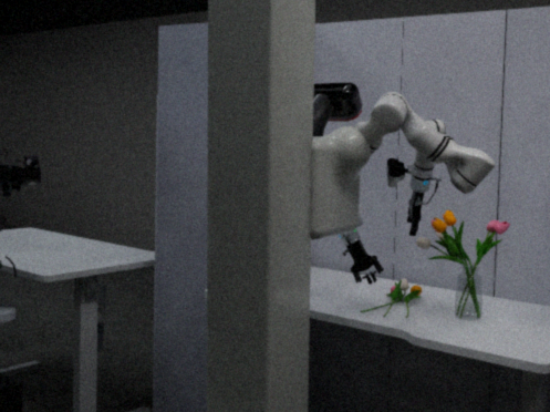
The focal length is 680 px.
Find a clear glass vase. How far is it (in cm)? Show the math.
Position in the image: (473, 297)
Opposite edges: (468, 263), (468, 320)
Size in pixels = 320 - 263 = 57 px
True size ≈ 17.2 cm
Distance from the camera = focal length * true size / size in pixels = 680 * 17.2 / 57 = 205.2 cm
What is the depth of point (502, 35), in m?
2.349
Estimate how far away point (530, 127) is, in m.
2.301
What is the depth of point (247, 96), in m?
1.558
